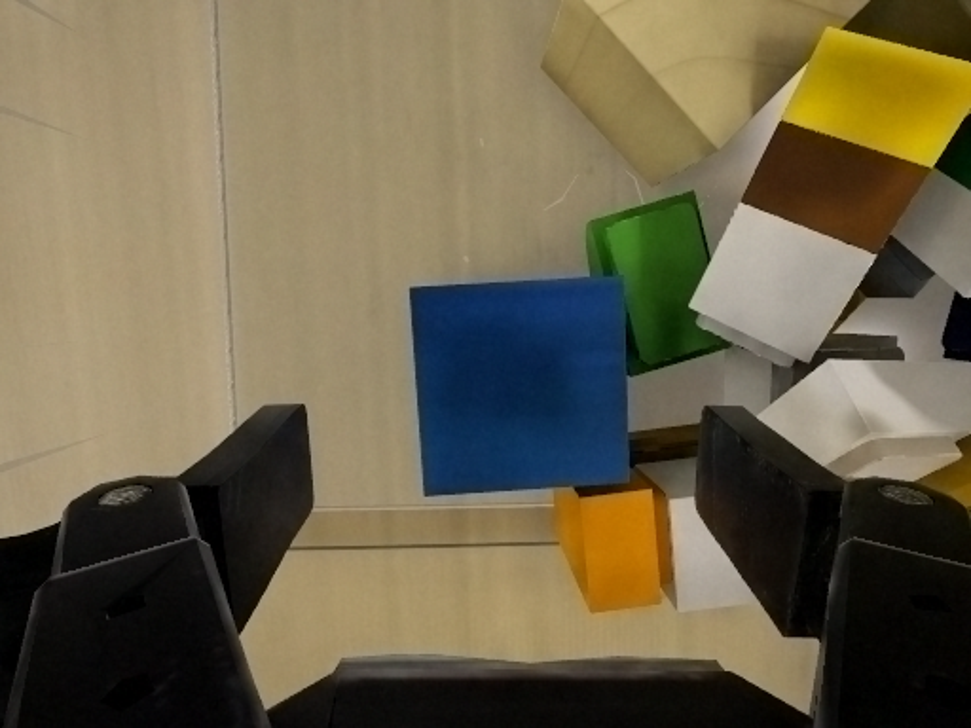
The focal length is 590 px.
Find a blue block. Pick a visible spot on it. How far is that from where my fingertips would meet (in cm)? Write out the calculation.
Where the fingertips would meet: pixel (502, 439), depth ≈ 12.0 cm
Blue block: pixel (531, 349), depth ≈ 14.3 cm
Ahead = object depth − fingertip depth = 14.3 − 12.0 = 2.3 cm
Right of the fingertips ≈ 0.8 cm
Down from the fingertips ≈ -1.9 cm
Straight-line distance = √(ahead² + right² + down²) = √(2.3² + 0.8² + (-1.9)²) = 3.1 cm
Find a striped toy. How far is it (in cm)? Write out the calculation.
Location: (827, 236)
Edges: (760, 157), (896, 225)
Size in the image = √((896 − 760)² + (225 − 157)²) = 152 px
Real size ≈ 3.2 cm
Distance = focal length × real size ÷ size in the image = 590 × 3.2 ÷ 152 = 12.4 cm
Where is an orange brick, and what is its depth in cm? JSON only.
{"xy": [632, 543], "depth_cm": 15.3}
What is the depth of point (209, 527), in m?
0.074
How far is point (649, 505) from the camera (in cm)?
15.3
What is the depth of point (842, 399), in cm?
13.1
